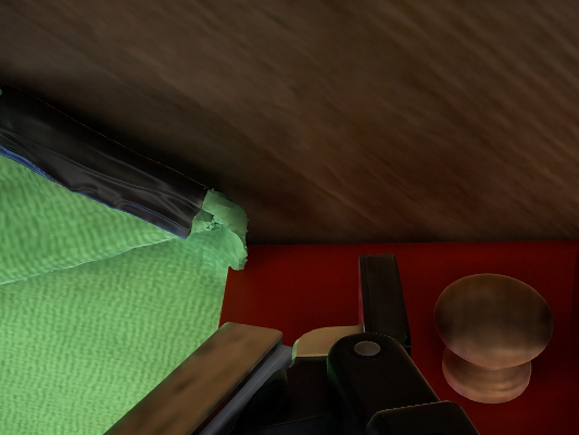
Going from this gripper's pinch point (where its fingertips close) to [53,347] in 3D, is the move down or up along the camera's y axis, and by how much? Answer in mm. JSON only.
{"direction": "down", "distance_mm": 22}

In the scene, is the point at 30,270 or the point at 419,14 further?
the point at 30,270

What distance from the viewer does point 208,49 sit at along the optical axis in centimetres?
17.9

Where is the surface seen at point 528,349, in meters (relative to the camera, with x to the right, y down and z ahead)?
(0.045, 0.025, 0.156)

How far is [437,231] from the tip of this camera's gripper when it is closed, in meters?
0.042

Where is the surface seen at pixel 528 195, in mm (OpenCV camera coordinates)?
(59, -5, 203)

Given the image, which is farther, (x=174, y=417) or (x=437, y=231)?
(x=437, y=231)

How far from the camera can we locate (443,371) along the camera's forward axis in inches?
6.84

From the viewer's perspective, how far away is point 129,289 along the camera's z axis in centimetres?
22.6

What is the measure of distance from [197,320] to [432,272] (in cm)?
7.1

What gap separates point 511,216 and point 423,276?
0.092ft

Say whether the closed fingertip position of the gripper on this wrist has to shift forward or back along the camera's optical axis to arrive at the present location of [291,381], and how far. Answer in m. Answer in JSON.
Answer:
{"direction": "back", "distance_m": 0.043}

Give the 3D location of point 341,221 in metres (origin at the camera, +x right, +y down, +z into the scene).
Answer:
(0.013, 0.001, 0.210)

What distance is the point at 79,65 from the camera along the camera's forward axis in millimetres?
183

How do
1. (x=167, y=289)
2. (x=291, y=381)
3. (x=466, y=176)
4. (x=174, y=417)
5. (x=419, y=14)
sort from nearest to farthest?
(x=174, y=417) → (x=291, y=381) → (x=419, y=14) → (x=466, y=176) → (x=167, y=289)

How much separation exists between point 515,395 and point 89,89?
11.3cm

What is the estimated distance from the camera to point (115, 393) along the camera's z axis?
0.843ft

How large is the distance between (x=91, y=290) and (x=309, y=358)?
0.358 ft

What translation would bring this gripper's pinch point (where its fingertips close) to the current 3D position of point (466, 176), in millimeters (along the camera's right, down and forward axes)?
(3, -25, 29)

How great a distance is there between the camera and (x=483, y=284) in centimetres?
16.5

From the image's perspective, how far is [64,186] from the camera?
7.44 inches

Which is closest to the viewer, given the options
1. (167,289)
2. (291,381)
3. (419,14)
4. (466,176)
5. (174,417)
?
(174,417)

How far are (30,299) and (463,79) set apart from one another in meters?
0.131

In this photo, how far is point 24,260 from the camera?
0.200 metres

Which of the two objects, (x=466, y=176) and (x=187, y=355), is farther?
(x=187, y=355)

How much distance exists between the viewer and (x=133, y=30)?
0.580ft

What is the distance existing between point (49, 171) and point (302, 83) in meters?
0.060
